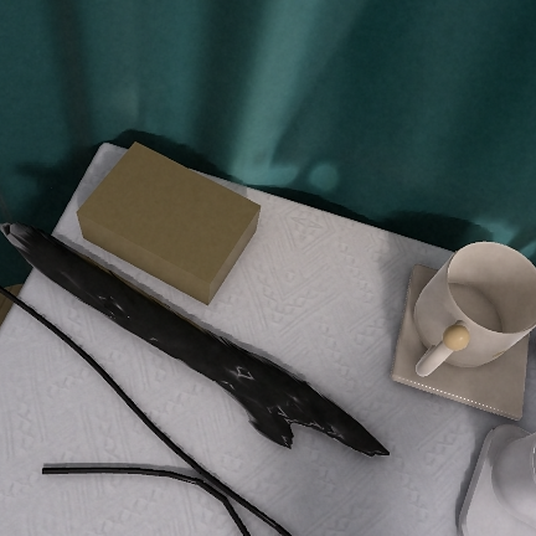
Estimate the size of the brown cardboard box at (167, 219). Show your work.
Actual span ≈ 16.7 cm
Edges: (100, 183), (238, 258)
Span in the image = √((238 - 100)² + (258 - 183)²) = 157 px
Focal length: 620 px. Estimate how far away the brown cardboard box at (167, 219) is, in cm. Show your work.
Distance = focal length · actual span / span in the image = 620 · 16.7 / 157 = 65.9 cm
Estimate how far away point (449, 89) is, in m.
0.573
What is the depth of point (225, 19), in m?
0.589
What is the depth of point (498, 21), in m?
0.501
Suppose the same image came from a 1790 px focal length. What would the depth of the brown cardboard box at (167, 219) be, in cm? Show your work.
Distance = focal length · actual span / span in the image = 1790 · 16.7 / 157 = 190.4 cm
